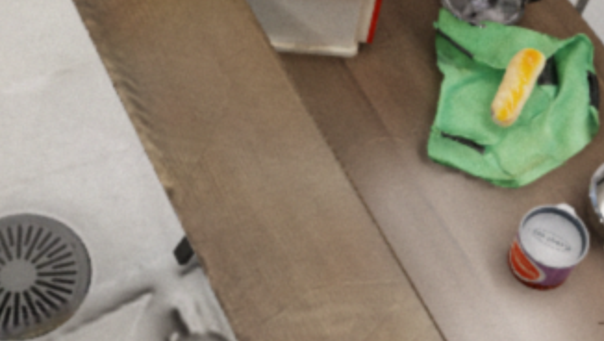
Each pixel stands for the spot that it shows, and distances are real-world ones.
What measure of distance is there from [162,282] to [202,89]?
861 millimetres

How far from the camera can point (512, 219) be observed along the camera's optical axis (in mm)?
997

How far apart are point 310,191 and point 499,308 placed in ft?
0.764

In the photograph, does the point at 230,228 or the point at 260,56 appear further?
the point at 260,56

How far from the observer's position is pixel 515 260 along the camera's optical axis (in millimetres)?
948

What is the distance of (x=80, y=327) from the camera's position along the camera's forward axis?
5.407 ft

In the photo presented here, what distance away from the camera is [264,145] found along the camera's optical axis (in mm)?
867

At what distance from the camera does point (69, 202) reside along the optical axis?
69.45 inches

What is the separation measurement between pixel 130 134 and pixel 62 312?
0.358 m

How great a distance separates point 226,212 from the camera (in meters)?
0.831

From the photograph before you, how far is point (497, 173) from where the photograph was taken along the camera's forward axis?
101.3 centimetres

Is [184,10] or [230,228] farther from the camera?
[184,10]

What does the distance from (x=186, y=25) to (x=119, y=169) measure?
36.06 inches

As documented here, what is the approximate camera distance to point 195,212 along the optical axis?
0.829 m

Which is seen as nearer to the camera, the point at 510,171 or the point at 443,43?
the point at 510,171

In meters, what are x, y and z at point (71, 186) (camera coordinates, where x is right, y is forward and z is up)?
(-0.402, 1.781, -0.027)

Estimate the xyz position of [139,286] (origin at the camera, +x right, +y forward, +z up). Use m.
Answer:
(-0.268, 1.693, -0.192)
